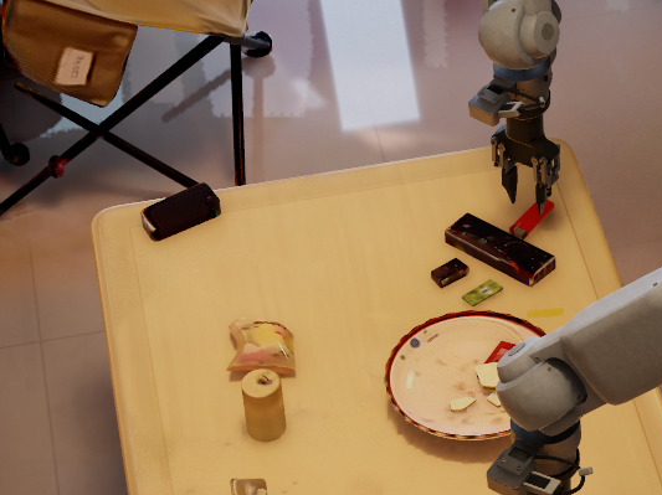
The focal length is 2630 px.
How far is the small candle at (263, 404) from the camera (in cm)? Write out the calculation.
True size ≈ 9.3 cm
Opposite edges: (259, 369), (268, 441)
Size in pixels = √((268 − 259)² + (441 − 369)²) = 73 px
Distance from the camera = focal length × true size / size in pixels = 2630 × 9.3 / 73 = 335.1 cm
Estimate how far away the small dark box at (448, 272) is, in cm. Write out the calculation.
True size ≈ 4.9 cm
Opposite edges: (434, 281), (465, 264)
Size in pixels = √((465 − 434)² + (281 − 264)²) = 35 px
Distance from the camera = focal length × true size / size in pixels = 2630 × 4.9 / 35 = 368.2 cm
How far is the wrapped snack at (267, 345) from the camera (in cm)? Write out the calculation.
True size ≈ 7.2 cm
Opposite edges: (237, 344), (292, 347)
Size in pixels = √((292 − 237)² + (347 − 344)²) = 55 px
Distance from the camera = focal length × true size / size in pixels = 2630 × 7.2 / 55 = 344.3 cm
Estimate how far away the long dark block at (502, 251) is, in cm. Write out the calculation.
True size ≈ 15.4 cm
Opposite edges: (450, 225), (547, 274)
Size in pixels = √((547 − 450)² + (274 − 225)²) = 109 px
Distance from the camera = focal length × true size / size in pixels = 2630 × 15.4 / 109 = 371.6 cm
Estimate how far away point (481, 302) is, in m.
3.48
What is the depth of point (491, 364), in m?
3.34
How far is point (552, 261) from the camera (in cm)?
350.3
